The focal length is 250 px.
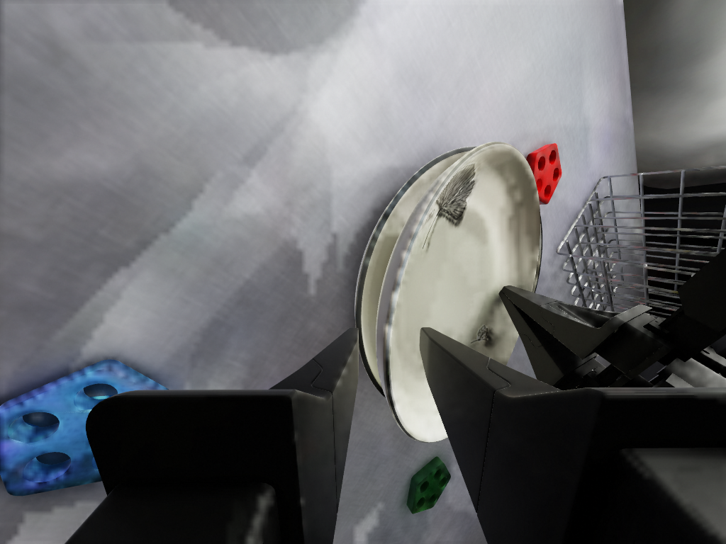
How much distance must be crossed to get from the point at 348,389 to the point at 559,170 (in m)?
0.28

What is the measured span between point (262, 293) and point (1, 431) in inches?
3.76

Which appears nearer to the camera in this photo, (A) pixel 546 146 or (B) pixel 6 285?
(B) pixel 6 285

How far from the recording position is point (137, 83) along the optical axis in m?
0.09

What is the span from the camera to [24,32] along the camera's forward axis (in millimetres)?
76

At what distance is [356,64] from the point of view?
0.13 metres

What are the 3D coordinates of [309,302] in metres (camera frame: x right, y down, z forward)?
(-0.031, 0.017, 0.143)

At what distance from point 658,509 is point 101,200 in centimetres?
15.7

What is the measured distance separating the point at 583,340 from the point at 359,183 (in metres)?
0.16

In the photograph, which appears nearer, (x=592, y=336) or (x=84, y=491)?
(x=84, y=491)

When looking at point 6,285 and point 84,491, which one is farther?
point 84,491

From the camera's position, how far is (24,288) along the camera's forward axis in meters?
0.09

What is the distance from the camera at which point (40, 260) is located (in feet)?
0.29

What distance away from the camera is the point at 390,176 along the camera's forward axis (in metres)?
0.15

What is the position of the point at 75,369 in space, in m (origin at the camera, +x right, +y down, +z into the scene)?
(-0.114, 0.039, 0.098)

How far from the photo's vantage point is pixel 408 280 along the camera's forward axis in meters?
0.14

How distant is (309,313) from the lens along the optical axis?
14.5 cm
